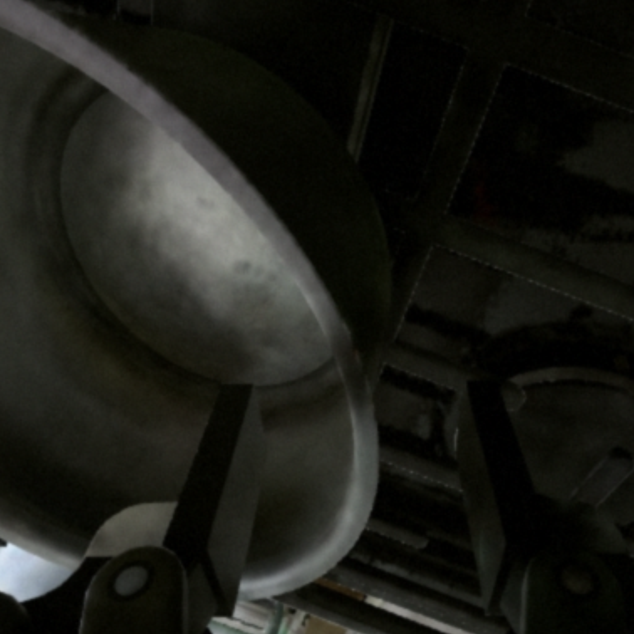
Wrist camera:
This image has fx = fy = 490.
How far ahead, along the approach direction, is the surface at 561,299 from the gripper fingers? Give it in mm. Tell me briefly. The surface at 561,299 is 112 mm ahead.
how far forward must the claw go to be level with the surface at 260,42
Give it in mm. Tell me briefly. Around 110 mm forward.
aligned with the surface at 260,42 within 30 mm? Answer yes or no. No
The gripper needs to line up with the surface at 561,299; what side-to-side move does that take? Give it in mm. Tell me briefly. From here, 87 mm to the right.
